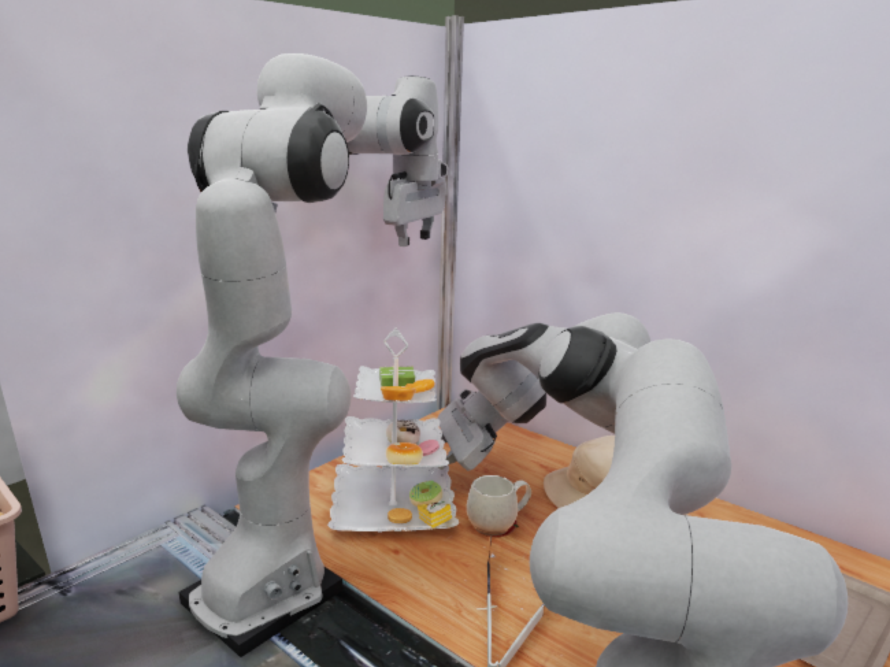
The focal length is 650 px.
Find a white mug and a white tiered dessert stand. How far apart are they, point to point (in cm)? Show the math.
White mug: at (489, 499), depth: about 118.4 cm
White tiered dessert stand: at (356, 499), depth: about 133.2 cm
Gap in the image plane: about 25.3 cm
Depth gap = 133.2 - 118.4 = 14.8 cm
Distance = sqrt(gap in the image plane^2 + depth gap^2) = sqrt(25.3^2 + 14.8^2) = 29.3 cm
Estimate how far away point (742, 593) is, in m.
0.51
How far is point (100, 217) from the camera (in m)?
1.02
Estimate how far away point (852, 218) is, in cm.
104.7
